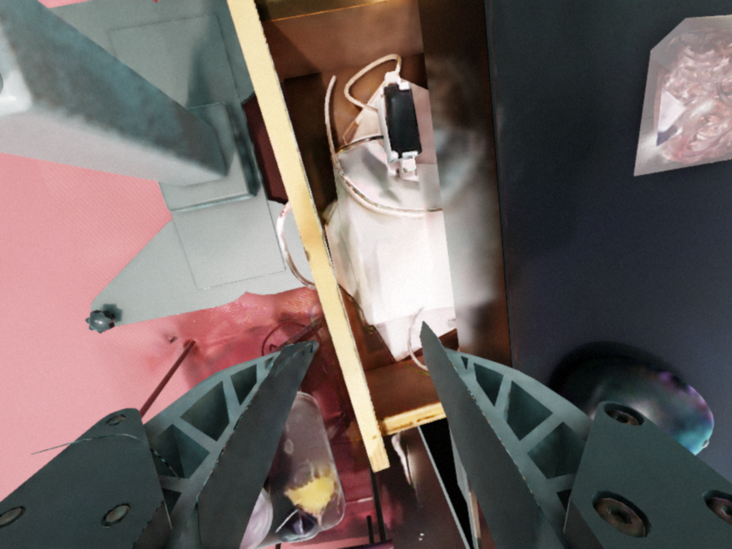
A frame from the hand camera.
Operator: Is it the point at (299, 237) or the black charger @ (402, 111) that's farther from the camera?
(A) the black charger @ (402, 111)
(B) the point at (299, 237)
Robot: B
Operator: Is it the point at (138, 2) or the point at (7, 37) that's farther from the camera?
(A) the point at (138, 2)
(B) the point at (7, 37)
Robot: A
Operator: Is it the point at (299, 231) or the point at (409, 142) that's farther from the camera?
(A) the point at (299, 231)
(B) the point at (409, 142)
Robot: B
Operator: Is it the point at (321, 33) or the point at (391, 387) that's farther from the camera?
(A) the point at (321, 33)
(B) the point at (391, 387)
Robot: B
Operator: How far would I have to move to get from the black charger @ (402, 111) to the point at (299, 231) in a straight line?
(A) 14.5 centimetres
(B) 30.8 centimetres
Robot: A
